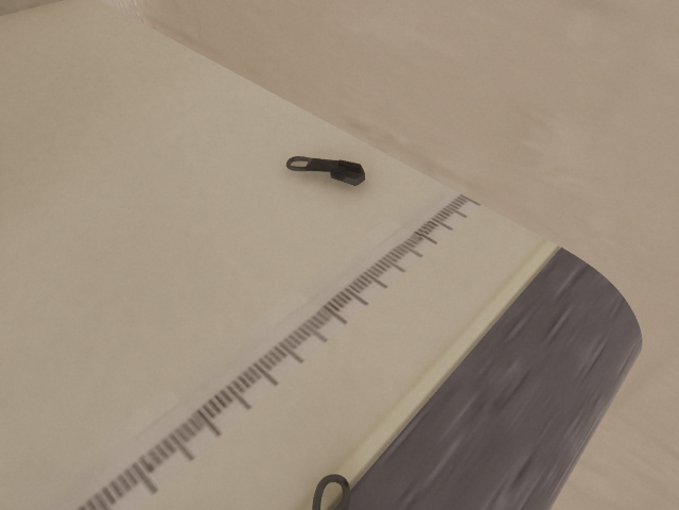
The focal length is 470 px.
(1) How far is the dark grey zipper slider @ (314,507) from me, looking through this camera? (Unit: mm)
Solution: I'd estimate 110 millimetres.
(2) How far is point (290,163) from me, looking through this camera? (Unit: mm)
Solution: I'd estimate 205 millimetres.
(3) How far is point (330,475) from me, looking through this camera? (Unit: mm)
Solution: I'd estimate 116 millimetres.
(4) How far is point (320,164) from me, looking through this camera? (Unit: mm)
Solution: I'd estimate 200 millimetres.
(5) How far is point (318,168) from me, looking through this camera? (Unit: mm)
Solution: I'd estimate 198 millimetres.
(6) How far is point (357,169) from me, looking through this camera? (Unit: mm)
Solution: I'd estimate 195 millimetres.
